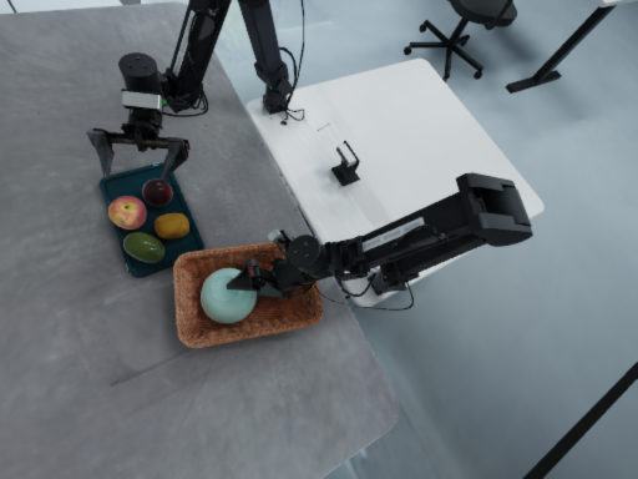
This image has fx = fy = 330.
<question>Depth of the golden yellow fruit located at column 162, row 226 from the viewer?
1: 147.6 cm
2: 71.1 cm
3: 637.1 cm
4: 306.7 cm</question>
<answer>2</answer>
<question>camera to the green fruit located at column 148, row 247 distance pls
1: 68.4 cm
2: 118.5 cm</question>
<answer>1</answer>
<question>Let me know the depth of the dark purple fruit located at column 160, row 195.
1: 33.5 cm
2: 7.0 cm
3: 73.2 cm
4: 15.3 cm</question>
<answer>3</answer>
<question>How far from the camera would you say the spot at column 31, row 359 is?
1: 91.3 cm
2: 60.9 cm</question>
<answer>2</answer>
<question>At what distance from the camera does the spot at column 391, row 237 appear?
1: 83.6 cm
2: 34.1 cm
3: 53.4 cm</question>
<answer>3</answer>
<question>Please report the distance between the lens and the spot at column 193, row 77.
1: 40.8 cm
2: 66.2 cm</question>
<answer>2</answer>
